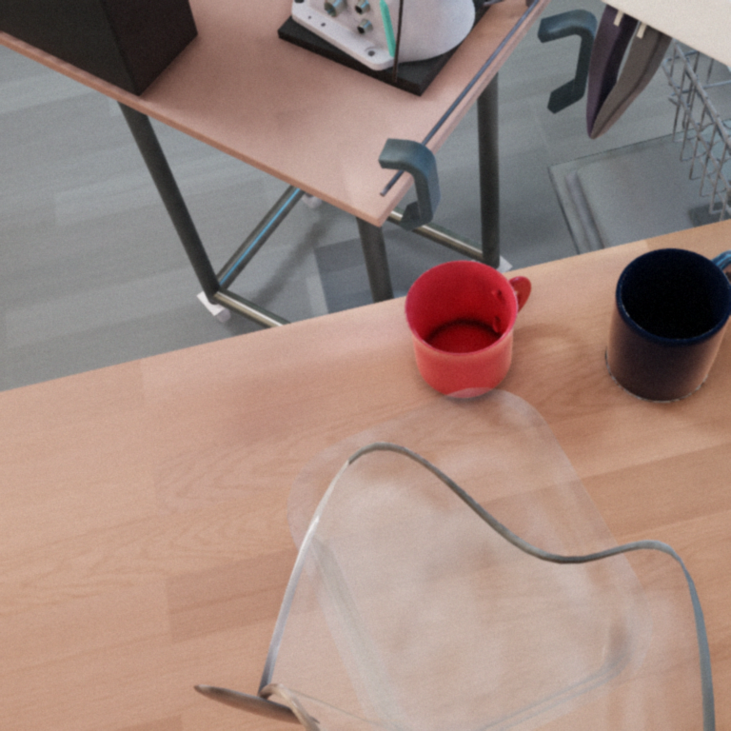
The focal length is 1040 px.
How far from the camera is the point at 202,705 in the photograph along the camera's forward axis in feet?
2.470

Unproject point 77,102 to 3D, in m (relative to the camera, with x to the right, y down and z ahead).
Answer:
(-0.650, -0.594, 2.359)

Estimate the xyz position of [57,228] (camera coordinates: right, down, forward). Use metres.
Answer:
(-0.643, -0.285, 2.180)

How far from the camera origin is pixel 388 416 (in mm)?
853

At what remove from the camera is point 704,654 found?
662mm

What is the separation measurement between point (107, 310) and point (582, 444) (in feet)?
4.672

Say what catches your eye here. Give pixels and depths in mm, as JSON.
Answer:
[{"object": "dishwasher rack", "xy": [699, 130], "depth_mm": 1201}, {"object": "red mug", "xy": [467, 314], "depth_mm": 882}, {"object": "dark blue mug", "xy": [662, 287], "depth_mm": 833}]

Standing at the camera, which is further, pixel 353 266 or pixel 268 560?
pixel 353 266

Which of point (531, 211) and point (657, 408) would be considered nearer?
point (657, 408)

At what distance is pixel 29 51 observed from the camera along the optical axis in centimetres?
130.4

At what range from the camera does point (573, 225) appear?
1.734 m

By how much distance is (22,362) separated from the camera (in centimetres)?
202.2

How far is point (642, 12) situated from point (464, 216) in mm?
1346

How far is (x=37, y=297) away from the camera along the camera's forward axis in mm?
2097

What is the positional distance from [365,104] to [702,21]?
56.5 cm

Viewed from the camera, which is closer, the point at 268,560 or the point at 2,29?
the point at 268,560

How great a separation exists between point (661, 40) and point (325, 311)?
4.255 ft

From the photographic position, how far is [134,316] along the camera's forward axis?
6.718 ft
